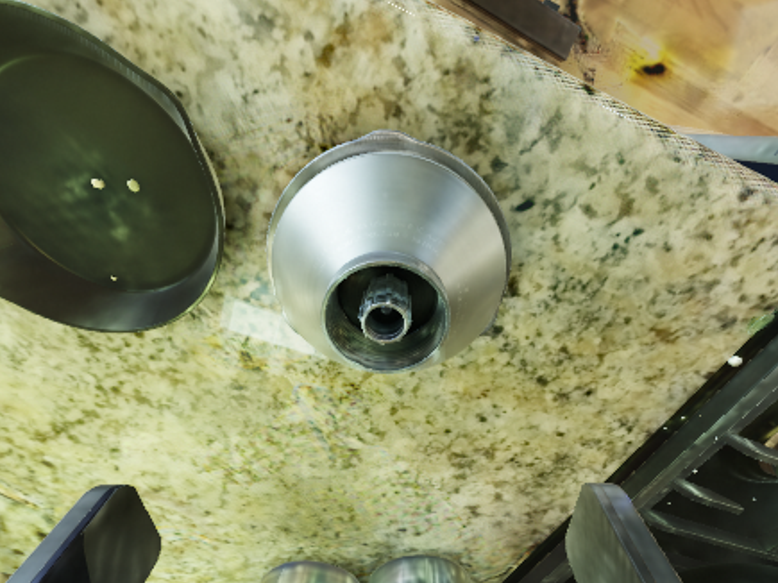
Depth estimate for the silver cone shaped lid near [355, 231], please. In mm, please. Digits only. 152
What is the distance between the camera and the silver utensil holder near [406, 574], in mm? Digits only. 368
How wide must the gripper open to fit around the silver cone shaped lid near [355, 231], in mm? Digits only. 127
